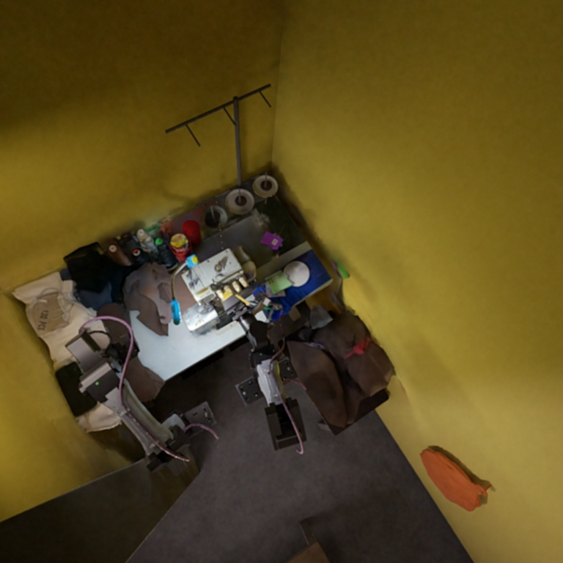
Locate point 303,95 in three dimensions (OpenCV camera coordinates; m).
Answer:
(0.063, -0.526, 1.175)

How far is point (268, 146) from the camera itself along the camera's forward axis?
1.569 meters

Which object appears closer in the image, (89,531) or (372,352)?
(89,531)

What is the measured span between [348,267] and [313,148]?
0.459 meters

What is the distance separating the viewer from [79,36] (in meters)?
0.819

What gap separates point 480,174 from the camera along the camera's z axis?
752 millimetres

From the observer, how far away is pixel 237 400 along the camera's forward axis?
84.88 inches

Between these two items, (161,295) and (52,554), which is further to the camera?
(161,295)

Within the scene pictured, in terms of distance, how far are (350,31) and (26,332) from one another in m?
1.345

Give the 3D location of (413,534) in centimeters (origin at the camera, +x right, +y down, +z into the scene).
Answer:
(64.6, 123.6, 202.8)

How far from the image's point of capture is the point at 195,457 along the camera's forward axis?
2063 millimetres

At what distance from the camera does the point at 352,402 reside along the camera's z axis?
158.5cm

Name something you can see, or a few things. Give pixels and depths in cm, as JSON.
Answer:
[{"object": "blue gooseneck lamp", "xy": [193, 261], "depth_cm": 138.1}]

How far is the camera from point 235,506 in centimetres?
201.0

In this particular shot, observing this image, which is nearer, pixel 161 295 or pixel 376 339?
pixel 161 295

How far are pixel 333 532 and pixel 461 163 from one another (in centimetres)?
188.9

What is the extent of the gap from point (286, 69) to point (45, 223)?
0.845 meters

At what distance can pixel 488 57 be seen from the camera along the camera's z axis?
623mm
